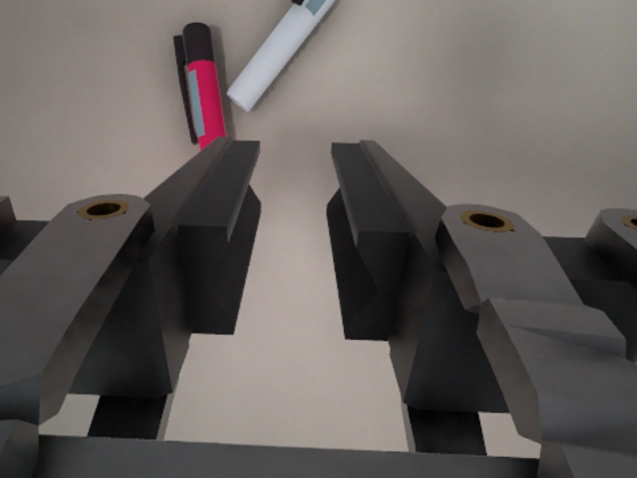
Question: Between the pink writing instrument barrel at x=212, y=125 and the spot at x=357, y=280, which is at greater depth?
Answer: the pink writing instrument barrel at x=212, y=125

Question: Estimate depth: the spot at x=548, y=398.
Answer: 2.5 centimetres

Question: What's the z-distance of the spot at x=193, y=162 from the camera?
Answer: 7.9 centimetres

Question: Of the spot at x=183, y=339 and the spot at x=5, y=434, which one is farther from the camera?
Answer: the spot at x=183, y=339

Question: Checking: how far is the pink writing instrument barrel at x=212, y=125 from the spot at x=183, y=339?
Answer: 9.8 centimetres

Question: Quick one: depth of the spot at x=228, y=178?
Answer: 7.4 centimetres

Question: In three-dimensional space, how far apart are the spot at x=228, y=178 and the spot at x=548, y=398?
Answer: 6.3 centimetres

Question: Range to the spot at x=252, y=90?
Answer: 13.7 centimetres

